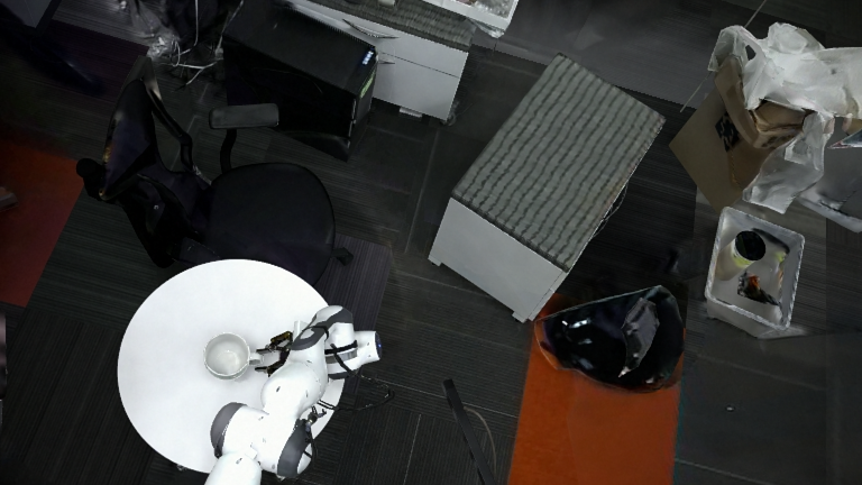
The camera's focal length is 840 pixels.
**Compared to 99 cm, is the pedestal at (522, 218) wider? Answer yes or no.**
no

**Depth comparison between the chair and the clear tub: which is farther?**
the clear tub

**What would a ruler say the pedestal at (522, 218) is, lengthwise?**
approx. 90 cm

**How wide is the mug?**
approx. 13 cm

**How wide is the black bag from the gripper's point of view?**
approx. 36 cm

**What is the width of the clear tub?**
approx. 36 cm

